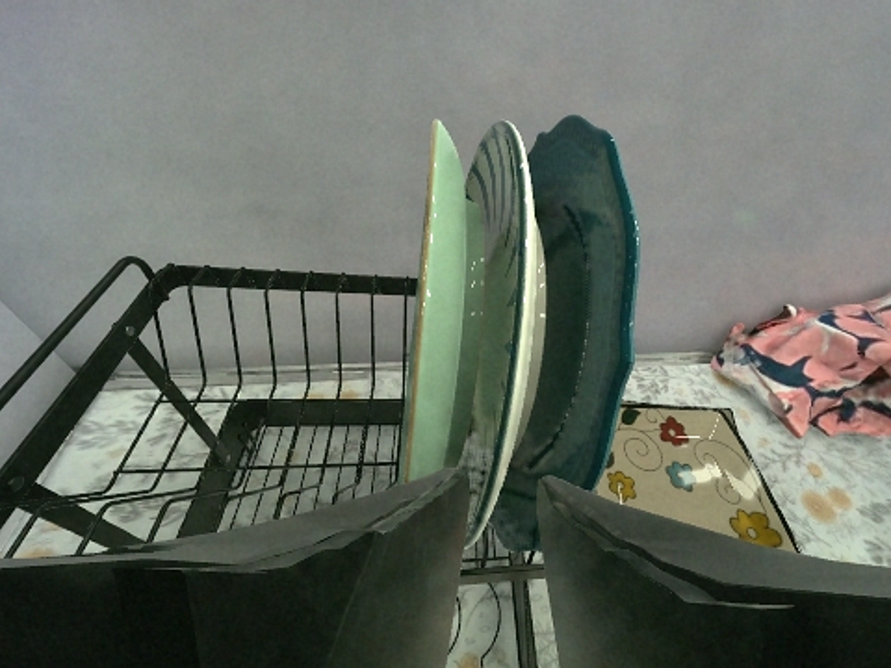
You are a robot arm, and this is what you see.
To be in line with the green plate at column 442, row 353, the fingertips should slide 1.7 cm to the left.
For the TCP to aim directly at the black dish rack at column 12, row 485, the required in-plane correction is 21.6 cm to the left and 7.2 cm down.
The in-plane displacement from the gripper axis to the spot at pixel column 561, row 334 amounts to 2.8 cm to the right and 1.5 cm down.
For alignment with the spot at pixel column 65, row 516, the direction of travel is left.
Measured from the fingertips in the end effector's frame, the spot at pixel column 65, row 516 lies 22.7 cm to the left, 11.2 cm down and 6.9 cm forward.
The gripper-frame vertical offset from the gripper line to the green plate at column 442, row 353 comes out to 1.0 cm up.
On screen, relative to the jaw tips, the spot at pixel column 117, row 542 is lower.
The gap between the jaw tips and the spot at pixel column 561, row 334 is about 9.5 cm.
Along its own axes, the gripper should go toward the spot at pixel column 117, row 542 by 23.6 cm to the left and 15.9 cm down.
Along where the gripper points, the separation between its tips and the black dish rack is 5.4 cm.
